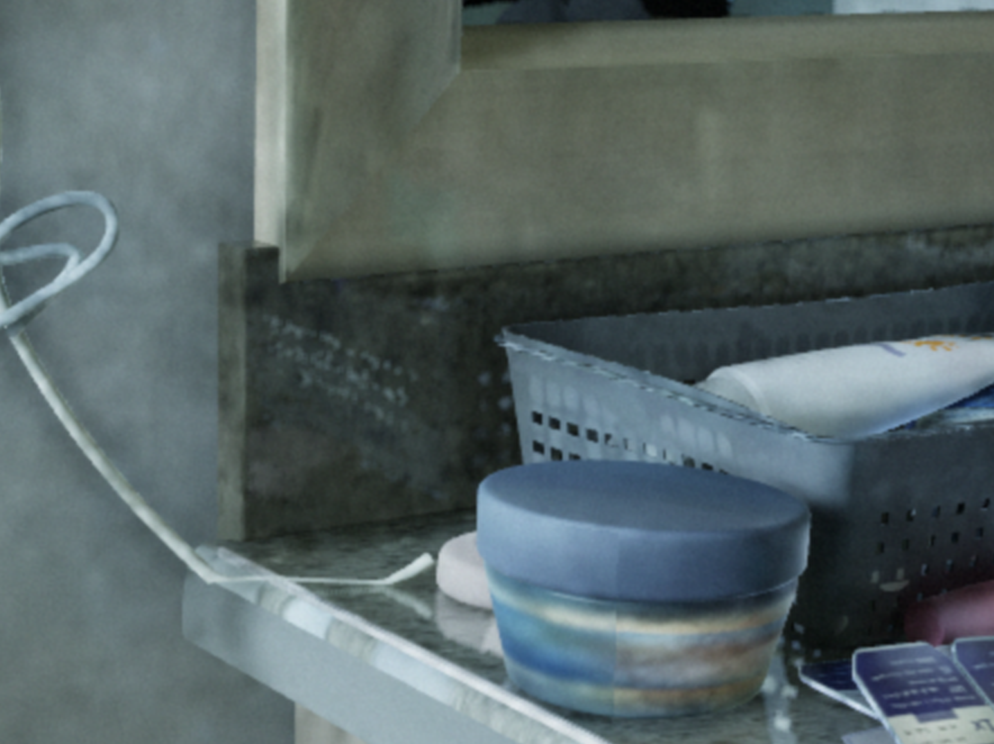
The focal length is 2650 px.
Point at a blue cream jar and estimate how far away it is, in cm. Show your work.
Location: (583, 554)
Edges: (486, 577), (791, 602)
Size in pixels = √((791 - 486)² + (602 - 577)²) = 306 px
Actual size ≈ 7.2 cm
Distance = focal length × actual size / size in pixels = 2650 × 7.2 / 306 = 62.4 cm
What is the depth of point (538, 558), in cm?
61.6
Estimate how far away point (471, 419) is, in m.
0.793
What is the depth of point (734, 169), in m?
0.820
